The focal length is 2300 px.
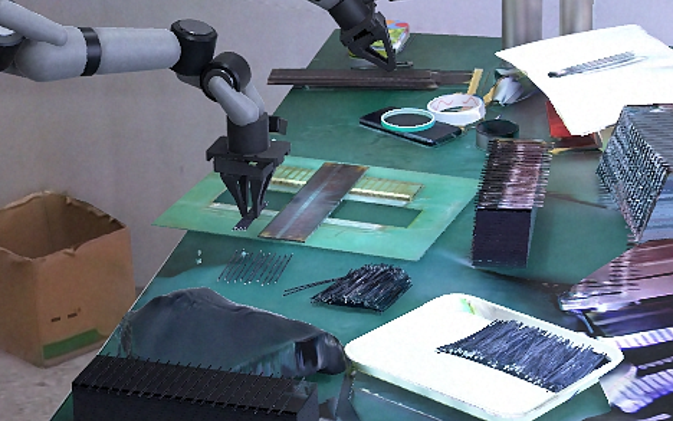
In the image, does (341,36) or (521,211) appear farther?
(341,36)

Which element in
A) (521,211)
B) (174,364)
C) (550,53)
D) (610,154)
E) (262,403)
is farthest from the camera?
(550,53)

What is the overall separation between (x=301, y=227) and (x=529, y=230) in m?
0.335

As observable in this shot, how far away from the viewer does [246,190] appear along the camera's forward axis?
10.304 ft

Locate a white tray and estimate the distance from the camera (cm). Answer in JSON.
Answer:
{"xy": [473, 392], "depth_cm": 272.1}

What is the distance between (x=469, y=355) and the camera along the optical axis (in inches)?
109.68

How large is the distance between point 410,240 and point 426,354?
0.346 m

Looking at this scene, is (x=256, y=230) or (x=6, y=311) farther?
(x=6, y=311)

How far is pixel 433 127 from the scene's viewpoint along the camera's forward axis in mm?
3509

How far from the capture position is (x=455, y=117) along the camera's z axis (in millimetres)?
3523

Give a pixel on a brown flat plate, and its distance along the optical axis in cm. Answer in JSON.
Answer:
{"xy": [322, 197], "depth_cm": 326.5}

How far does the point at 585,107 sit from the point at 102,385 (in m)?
1.107

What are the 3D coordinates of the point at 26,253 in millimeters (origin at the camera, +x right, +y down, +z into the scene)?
(-629, 88, 4672)

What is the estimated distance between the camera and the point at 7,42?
2.894 m

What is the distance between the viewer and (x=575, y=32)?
12.176 ft

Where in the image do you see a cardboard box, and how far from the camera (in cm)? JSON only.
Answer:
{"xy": [71, 265], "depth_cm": 444.9}

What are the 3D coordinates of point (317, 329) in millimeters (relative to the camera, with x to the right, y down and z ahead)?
(-24, 145, 2791)

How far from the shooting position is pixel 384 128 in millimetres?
3515

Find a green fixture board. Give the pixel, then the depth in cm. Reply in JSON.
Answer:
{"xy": [384, 186], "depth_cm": 330.7}

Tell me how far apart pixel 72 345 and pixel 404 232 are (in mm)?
1487

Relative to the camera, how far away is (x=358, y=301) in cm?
294.1
